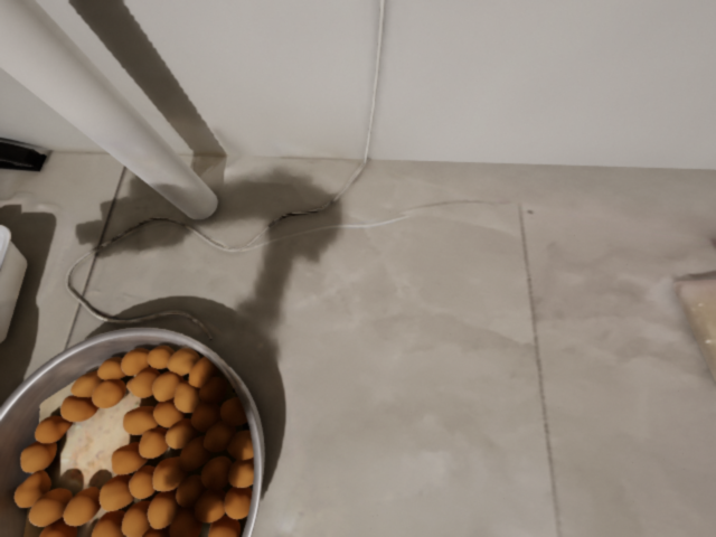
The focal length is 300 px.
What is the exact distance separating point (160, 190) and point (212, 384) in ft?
0.70

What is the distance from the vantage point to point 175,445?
0.962ft

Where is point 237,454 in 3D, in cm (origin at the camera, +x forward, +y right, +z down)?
(28.9, -11.7, 18.1)

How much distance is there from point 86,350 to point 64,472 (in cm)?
13.3

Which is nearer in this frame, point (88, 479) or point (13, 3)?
point (13, 3)

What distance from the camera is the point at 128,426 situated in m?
0.30

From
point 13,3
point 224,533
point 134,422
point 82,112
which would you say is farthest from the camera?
point 134,422

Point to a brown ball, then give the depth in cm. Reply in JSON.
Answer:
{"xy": [207, 391], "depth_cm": 30.5}

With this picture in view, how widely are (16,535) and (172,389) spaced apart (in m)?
0.19

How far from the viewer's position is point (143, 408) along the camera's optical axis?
30.6cm

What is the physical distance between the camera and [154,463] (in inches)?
12.18

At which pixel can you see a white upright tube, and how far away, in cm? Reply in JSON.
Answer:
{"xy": [109, 122], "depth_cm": 23.7}

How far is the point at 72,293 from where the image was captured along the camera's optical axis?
0.36m

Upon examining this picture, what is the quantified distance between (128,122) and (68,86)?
0.04 meters

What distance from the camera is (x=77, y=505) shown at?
0.28 m

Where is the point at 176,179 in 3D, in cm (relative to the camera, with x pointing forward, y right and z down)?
(31.8, -19.4, -9.5)

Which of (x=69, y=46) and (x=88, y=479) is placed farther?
(x=88, y=479)

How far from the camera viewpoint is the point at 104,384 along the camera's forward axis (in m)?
0.31

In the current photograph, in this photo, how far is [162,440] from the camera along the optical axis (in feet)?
0.98
